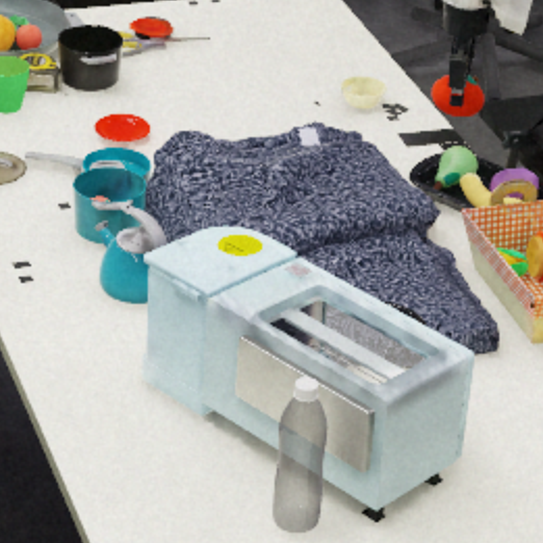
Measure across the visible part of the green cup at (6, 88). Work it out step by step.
True size ≈ 10.4 cm
Edge pixels: (6, 56), (6, 114)
Apparent size = 114 - 56 = 58 px
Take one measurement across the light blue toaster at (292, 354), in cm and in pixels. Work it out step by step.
True size ≈ 49.5 cm
Edge pixels: (149, 268), (461, 457)
Apparent size = √((461 - 149)² + (457 - 268)²) = 365 px
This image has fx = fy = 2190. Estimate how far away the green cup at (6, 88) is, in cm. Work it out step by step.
Distance from the camera = focal length · true size / apparent size = 2190 · 10.4 / 58 = 392.7 cm
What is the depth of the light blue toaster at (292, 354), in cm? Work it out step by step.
Distance from the camera = focal length · true size / apparent size = 2190 · 49.5 / 365 = 297.0 cm
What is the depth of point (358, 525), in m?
2.859
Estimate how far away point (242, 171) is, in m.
3.449
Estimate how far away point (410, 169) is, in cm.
370.9
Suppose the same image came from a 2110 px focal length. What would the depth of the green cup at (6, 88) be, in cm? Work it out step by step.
Distance from the camera = focal length · true size / apparent size = 2110 · 10.4 / 58 = 378.3 cm
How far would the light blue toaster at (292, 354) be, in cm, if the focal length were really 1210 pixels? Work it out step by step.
Distance from the camera = focal length · true size / apparent size = 1210 · 49.5 / 365 = 164.1 cm
